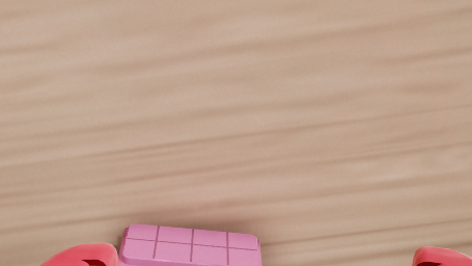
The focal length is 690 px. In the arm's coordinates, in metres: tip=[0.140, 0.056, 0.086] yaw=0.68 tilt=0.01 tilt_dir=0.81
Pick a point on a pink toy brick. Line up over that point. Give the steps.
Pink toy brick: at (162, 260)
Going straight down, the gripper lands at: (207, 105)
Offset right in the image: about -0.009 m
Offset up in the image: about -0.029 m
Image right, in the arm's axes = (cos(yaw), sin(yaw)) = (cos(0.68), sin(0.68)) = (0.778, 0.629)
Image up, in the arm's axes = (-sin(yaw), cos(yaw)) = (-0.629, 0.778)
Move = offset right * image right + offset up * image up = -0.009 * (0.778, 0.629) + (-0.029) * (-0.629, 0.778) = (0.011, -0.028) m
New position = tip + move = (0.140, 0.056) + (0.011, -0.028) = (0.151, 0.028) m
Distance to move = sqrt(0.011^2 + (-0.028)^2) = 0.030 m
Lined up before the move (within 0.02 m)? 0.030 >= 0.02, so no
